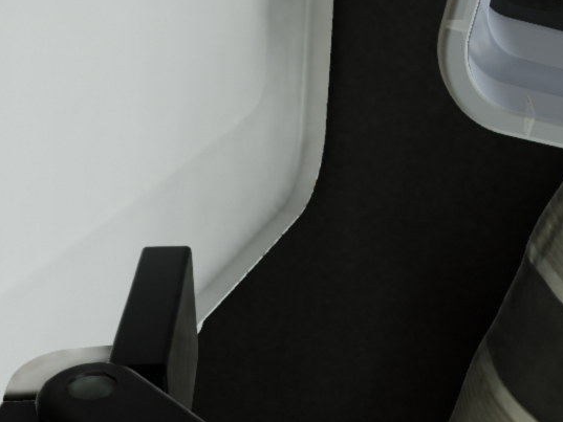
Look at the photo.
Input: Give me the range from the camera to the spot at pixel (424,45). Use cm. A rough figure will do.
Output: Depth: 62 centimetres.
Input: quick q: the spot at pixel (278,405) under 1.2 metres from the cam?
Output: Yes.
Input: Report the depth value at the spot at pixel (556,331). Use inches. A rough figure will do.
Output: 23 inches or so.
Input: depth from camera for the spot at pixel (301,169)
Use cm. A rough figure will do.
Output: It's roughly 64 centimetres from the lens.
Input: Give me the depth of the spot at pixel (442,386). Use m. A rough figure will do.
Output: The camera is 0.72 metres from the spot at pixel (442,386).
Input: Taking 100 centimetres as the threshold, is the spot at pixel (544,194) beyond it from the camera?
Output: No.
